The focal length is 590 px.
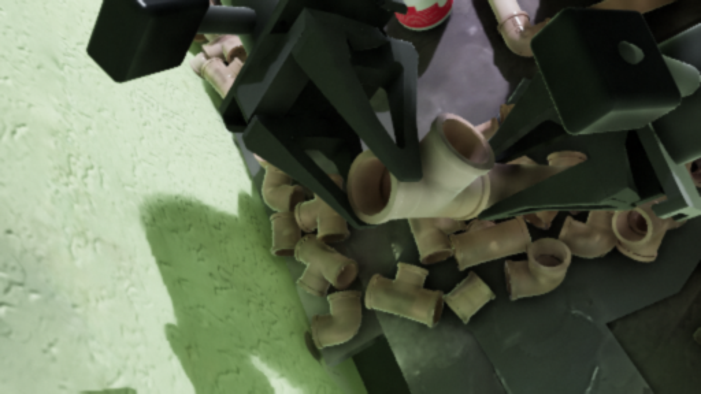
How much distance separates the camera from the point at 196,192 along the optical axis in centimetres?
58.5

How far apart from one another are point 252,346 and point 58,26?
13.07 inches

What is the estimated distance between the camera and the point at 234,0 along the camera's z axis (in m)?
0.319

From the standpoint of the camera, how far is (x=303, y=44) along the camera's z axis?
266 millimetres

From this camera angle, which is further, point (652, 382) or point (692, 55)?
point (652, 382)

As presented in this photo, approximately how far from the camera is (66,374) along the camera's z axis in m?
0.313

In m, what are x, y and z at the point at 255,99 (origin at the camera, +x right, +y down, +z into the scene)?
(-0.048, -0.049, 0.298)

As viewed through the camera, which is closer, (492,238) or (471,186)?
(471,186)

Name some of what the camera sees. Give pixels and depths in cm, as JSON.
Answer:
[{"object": "tee pipe fitting", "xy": [462, 194], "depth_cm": 29.7}, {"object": "pipe coupling", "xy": [464, 298], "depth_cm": 55.2}, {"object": "elbow pipe fitting", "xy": [549, 274], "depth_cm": 51.9}]

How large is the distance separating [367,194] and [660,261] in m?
0.368

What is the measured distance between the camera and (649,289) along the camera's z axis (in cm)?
53.0

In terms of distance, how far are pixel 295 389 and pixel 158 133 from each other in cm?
27.9

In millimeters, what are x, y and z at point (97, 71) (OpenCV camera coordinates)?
(-233, -115, 546)

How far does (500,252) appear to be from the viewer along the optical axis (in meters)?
0.540

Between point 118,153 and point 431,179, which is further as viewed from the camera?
point 118,153

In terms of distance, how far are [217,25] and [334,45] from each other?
6.5 cm

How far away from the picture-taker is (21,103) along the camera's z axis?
0.415m

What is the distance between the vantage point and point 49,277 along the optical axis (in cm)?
34.3
